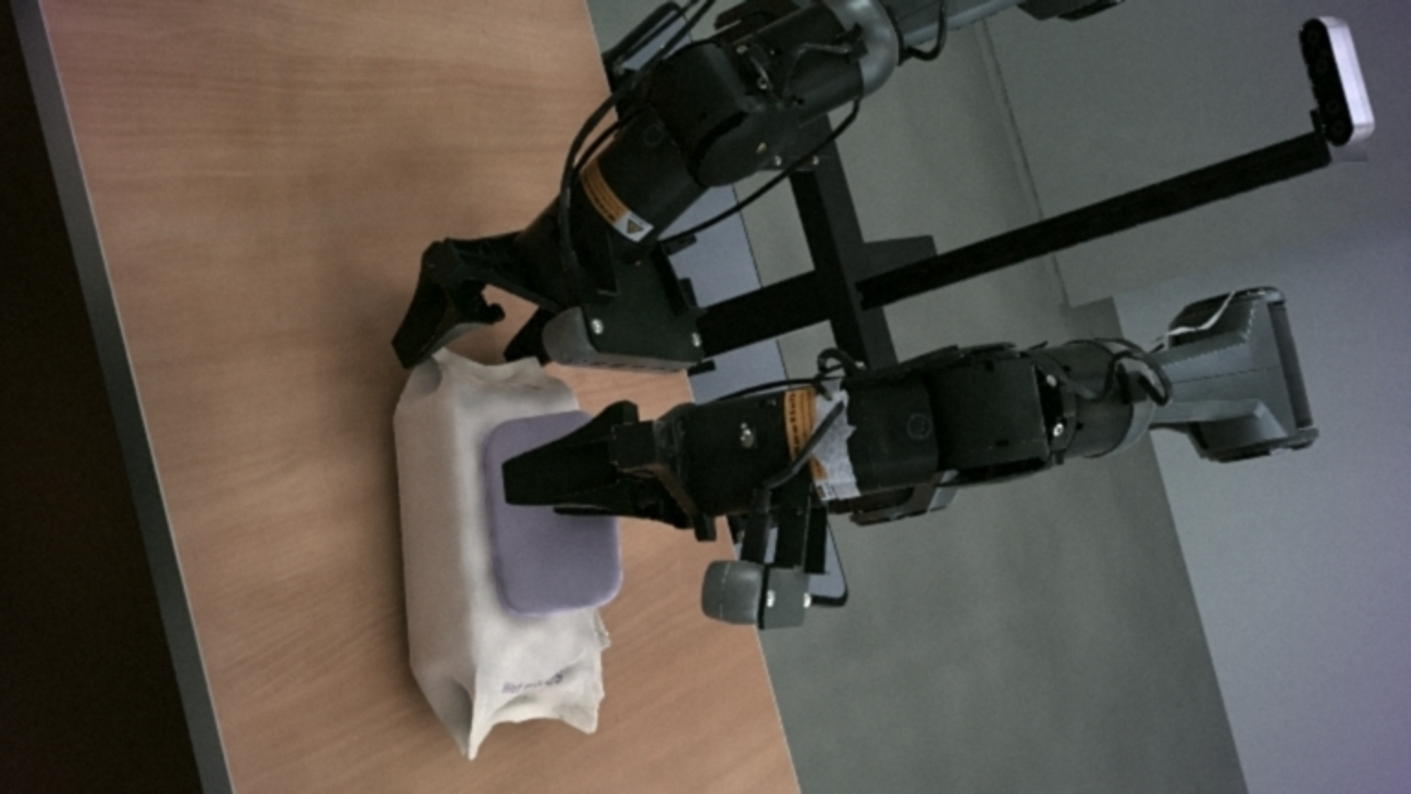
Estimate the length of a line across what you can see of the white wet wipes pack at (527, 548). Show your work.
Physical size ~ 12.7 cm
Endpoints: (404, 557), (619, 542)
Size in the image = sqrt((619 - 404)**2 + (557 - 542)**2) = 216 px
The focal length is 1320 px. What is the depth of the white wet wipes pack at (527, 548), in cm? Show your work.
Distance from the camera = focal length * physical size / size in the image = 1320 * 12.7 / 216 = 77.6 cm
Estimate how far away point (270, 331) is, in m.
0.729
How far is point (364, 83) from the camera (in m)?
0.826
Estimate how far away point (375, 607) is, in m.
0.742
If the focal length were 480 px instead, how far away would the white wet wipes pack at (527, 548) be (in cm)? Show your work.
Distance from the camera = focal length * physical size / size in the image = 480 * 12.7 / 216 = 28.2 cm
